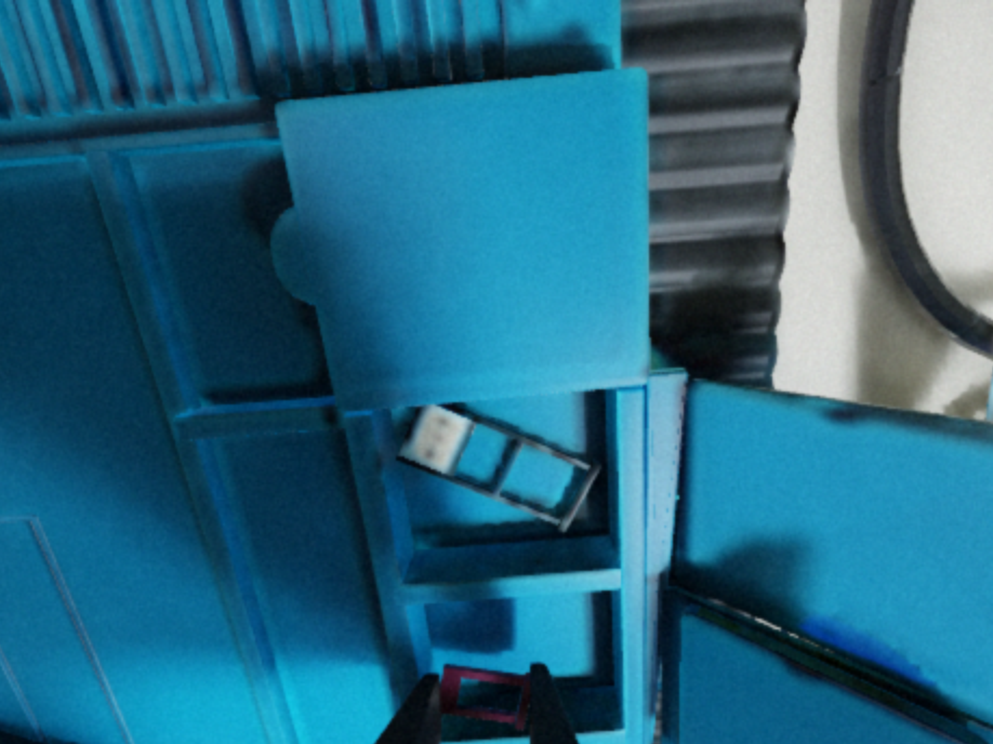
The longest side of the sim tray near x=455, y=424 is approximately 3.7 centimetres.
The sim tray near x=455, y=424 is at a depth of 9.0 centimetres.
